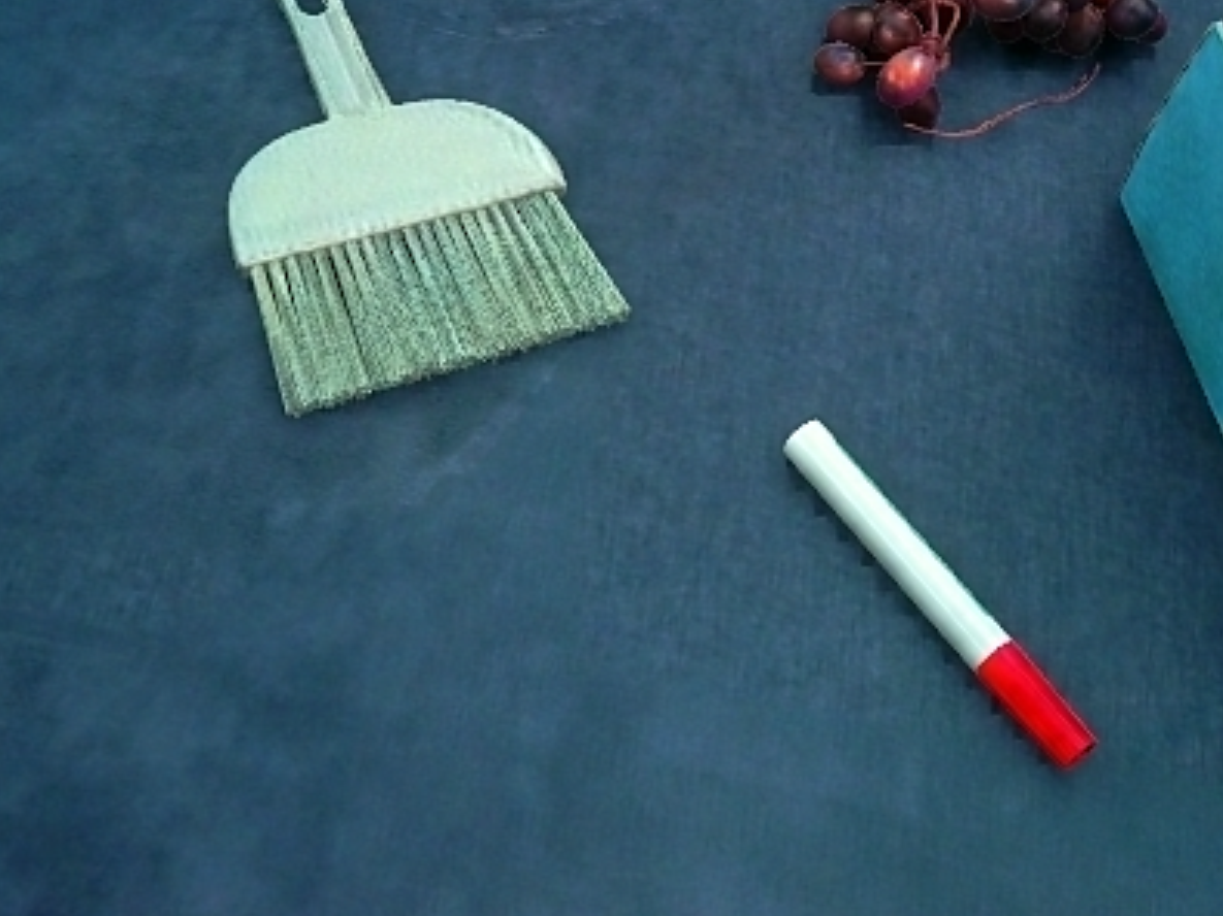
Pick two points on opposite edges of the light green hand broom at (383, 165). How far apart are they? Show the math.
True span: about 10.8 cm
Edges: (229, 218), (516, 120)
Span in the image = sqrt((516 - 229)^2 + (218 - 120)^2) = 303 px
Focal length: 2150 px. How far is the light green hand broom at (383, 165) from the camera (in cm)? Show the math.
Distance = focal length * true span / span in the image = 2150 * 10.8 / 303 = 76.6 cm
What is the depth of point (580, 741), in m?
0.654
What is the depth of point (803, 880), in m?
0.640
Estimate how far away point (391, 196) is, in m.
0.746
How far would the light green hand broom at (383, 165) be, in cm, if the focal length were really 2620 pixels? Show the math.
Distance = focal length * true span / span in the image = 2620 * 10.8 / 303 = 93.4 cm
